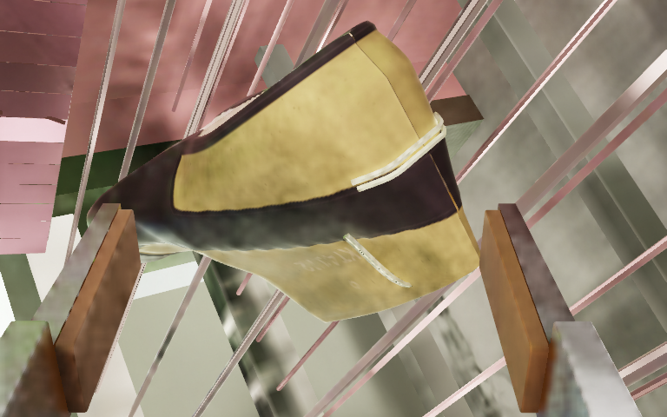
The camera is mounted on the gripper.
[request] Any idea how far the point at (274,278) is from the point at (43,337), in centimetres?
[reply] It's about 22 cm.
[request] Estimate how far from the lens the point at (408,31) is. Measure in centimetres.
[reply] Roughly 120 cm.
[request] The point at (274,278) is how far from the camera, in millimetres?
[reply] I'd say 345 mm.
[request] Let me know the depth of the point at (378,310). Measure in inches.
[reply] 13 in, roughly.
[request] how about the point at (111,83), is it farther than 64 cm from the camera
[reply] Yes
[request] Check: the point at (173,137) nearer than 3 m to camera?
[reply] Yes
